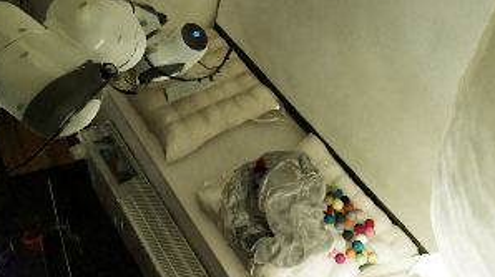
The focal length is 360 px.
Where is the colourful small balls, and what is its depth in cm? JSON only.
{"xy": [338, 211], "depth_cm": 93.2}
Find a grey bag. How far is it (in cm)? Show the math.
Pixel: (288, 219)
Edges: (227, 220), (323, 201)
Size in pixels = sqrt((323 - 227)**2 + (220 - 201)**2) = 98 px
True size ~ 24.2 cm
Depth = focal length * true size / size in pixels = 360 * 24.2 / 98 = 88.9 cm
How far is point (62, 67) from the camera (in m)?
0.435
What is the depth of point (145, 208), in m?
1.147
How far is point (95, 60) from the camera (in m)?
0.504
